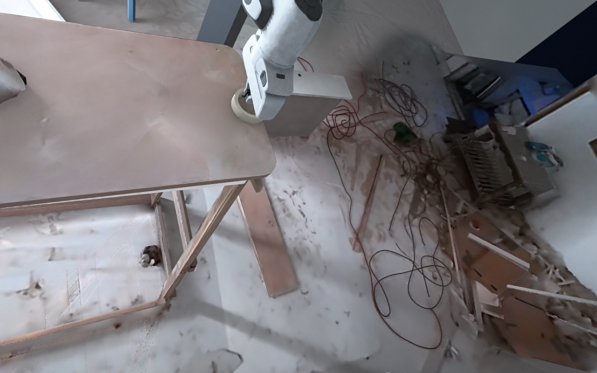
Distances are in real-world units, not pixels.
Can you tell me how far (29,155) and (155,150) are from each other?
208 millimetres

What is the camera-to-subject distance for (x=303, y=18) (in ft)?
2.20

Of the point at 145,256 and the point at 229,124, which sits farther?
the point at 145,256

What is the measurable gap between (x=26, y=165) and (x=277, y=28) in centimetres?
50.2

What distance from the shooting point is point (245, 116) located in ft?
2.90

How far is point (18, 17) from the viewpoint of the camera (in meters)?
0.74

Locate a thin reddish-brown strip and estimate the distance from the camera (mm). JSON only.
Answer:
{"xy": [369, 198], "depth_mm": 2582}

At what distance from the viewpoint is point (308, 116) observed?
2328mm

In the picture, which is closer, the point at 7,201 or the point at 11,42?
the point at 7,201

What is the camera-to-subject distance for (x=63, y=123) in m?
0.69

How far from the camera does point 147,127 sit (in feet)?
2.51

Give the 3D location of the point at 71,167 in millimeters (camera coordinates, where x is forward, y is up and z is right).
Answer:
(659, 34, -405)

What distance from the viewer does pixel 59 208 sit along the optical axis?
157.9 centimetres

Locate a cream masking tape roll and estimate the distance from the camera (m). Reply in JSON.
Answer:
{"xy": [237, 107], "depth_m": 0.880}

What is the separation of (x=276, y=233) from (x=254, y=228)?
0.13 metres

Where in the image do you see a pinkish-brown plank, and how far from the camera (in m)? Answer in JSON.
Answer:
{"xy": [275, 250], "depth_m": 2.029}

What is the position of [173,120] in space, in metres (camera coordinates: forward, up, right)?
(0.804, 0.143, -0.271)

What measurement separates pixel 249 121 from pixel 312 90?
1259 millimetres

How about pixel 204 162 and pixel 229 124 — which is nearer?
pixel 204 162

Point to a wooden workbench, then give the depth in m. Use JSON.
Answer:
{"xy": [121, 140], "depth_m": 0.726}

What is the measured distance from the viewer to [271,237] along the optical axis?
205.1cm
